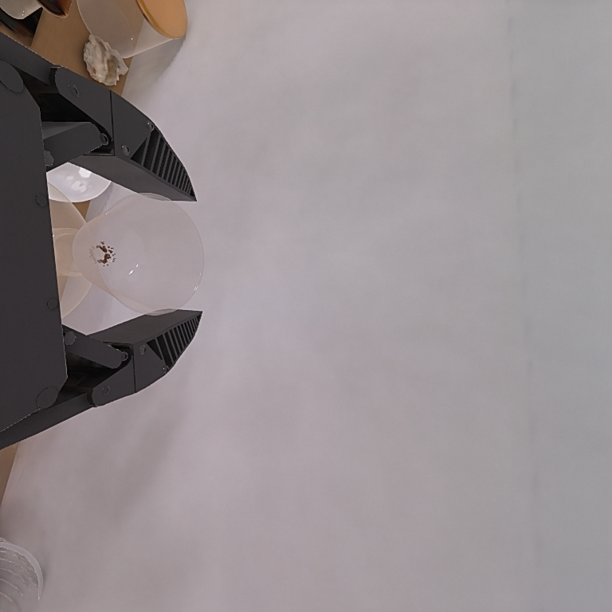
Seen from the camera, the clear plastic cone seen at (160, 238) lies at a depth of 182 millimetres.
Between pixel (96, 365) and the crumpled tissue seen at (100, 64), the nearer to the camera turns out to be pixel (96, 365).
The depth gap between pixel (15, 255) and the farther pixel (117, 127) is 41 millimetres.
